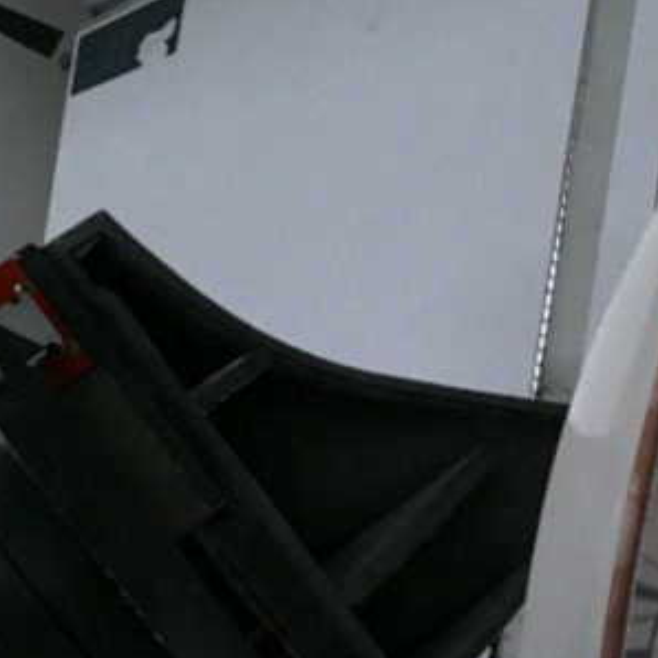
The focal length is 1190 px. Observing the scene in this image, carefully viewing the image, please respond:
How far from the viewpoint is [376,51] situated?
0.499 m

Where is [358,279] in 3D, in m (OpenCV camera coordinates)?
(0.012, -0.019, 0.474)

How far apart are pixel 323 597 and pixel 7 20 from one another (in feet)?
2.041

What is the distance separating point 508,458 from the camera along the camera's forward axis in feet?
0.752

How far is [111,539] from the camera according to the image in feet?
0.588

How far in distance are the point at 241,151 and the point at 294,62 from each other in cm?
4.7

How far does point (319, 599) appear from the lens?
0.195 metres

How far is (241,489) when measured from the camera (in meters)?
0.194

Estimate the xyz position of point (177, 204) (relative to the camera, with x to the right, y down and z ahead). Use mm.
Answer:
(-73, -59, 593)

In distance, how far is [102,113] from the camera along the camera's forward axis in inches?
26.54

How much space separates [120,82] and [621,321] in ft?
1.926

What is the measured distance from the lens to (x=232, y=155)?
564 mm

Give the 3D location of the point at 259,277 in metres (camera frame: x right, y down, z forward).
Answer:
(-0.030, -0.022, 0.527)

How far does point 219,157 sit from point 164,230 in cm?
5.0

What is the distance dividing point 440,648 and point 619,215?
207mm

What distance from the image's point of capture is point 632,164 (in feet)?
1.257

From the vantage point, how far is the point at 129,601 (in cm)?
18.7
